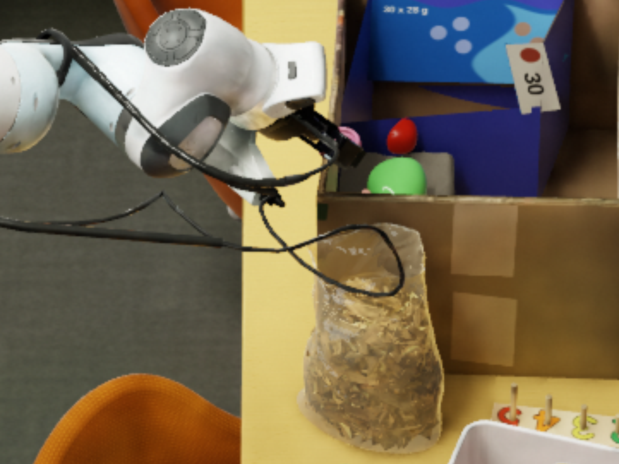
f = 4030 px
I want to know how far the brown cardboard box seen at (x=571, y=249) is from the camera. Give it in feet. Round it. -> Approximately 15 feet.
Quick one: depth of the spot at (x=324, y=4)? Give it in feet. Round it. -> Approximately 17 feet.
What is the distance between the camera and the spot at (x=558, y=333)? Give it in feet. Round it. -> Approximately 15 feet.
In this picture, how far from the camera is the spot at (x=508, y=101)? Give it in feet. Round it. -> Approximately 16 feet.
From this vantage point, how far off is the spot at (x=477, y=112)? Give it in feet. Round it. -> Approximately 16 feet.
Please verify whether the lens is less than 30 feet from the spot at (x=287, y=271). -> Yes.
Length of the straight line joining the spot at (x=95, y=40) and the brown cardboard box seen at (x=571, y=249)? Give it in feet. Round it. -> Approximately 2 feet.
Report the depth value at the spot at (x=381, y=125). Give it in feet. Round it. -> Approximately 16 feet.
